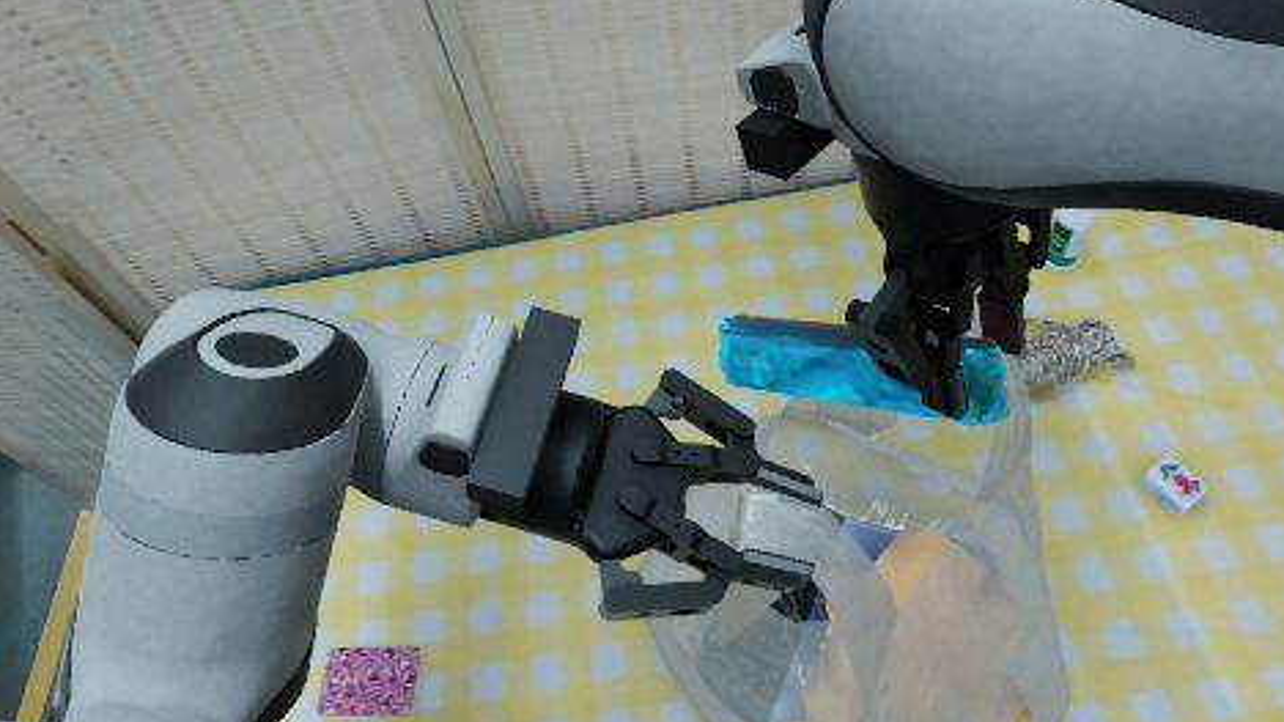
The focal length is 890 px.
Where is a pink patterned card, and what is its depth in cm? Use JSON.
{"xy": [388, 695], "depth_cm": 78.5}
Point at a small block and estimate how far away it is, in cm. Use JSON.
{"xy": [1164, 484], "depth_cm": 79.5}
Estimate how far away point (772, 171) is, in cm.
41.6
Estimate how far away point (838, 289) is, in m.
0.98
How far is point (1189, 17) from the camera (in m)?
0.17
